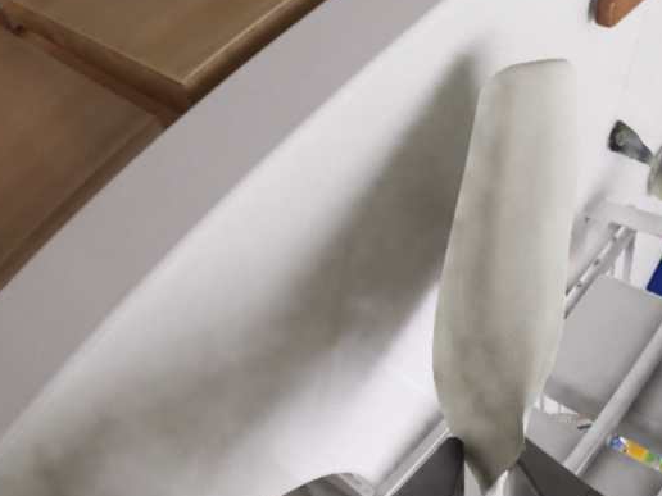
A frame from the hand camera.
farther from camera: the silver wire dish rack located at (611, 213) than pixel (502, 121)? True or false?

True

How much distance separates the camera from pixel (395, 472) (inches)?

The camera is 10.1 in from pixel (395, 472).

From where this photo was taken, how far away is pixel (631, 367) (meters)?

Looks like 0.246 m.

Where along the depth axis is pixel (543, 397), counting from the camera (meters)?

Pixel (543, 397) sits about 0.342 m away.

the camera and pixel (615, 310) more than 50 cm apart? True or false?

False

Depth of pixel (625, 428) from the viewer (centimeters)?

About 24.3 cm.

